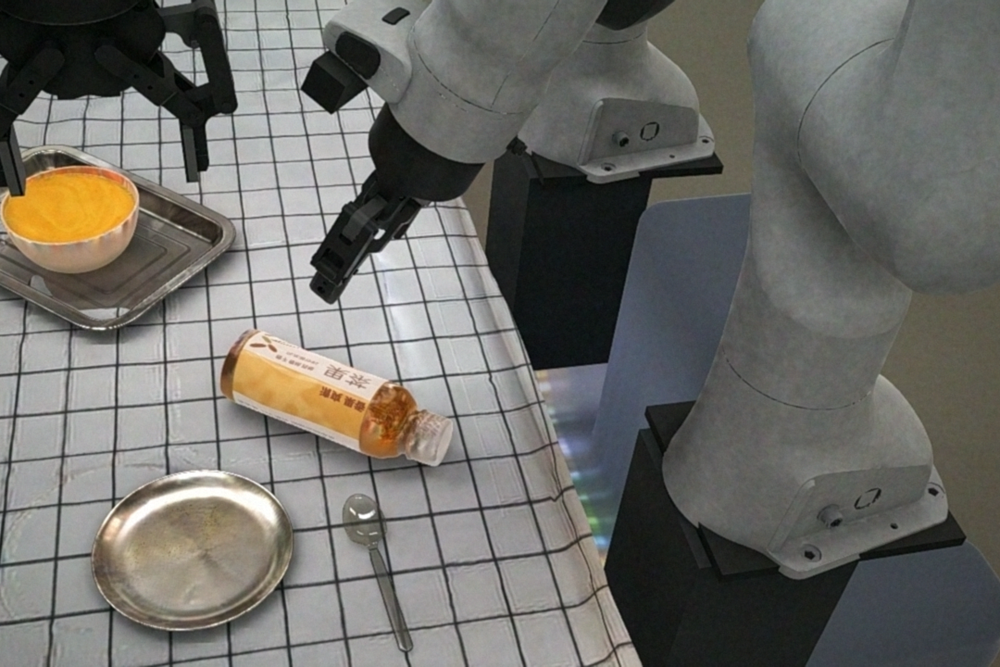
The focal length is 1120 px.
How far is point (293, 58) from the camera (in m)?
1.312
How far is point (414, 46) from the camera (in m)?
0.649
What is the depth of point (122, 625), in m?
0.748
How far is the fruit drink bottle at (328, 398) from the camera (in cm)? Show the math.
True size: about 15.8 cm
Opposite edges: (226, 358), (414, 432)
Size in the image = sqrt((414 - 226)^2 + (432 - 358)^2) = 202 px
Distance = focal length * true size / size in the image = 1120 * 15.8 / 202 = 87.6 cm
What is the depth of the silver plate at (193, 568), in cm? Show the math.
True size: about 13.8 cm
Opposite edges: (93, 575), (291, 525)
Size in the image = sqrt((291 - 93)^2 + (575 - 525)^2) = 204 px
Distance = focal length * true size / size in the image = 1120 * 13.8 / 204 = 75.8 cm
